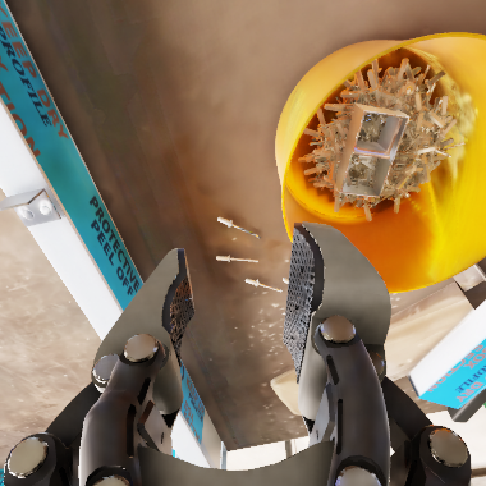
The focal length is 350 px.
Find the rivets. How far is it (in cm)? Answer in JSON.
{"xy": [397, 82], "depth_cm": 19.1}
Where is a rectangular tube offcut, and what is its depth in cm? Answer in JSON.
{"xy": [353, 124], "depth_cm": 19.5}
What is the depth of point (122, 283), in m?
0.257
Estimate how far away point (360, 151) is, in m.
0.197
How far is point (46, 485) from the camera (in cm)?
7.1
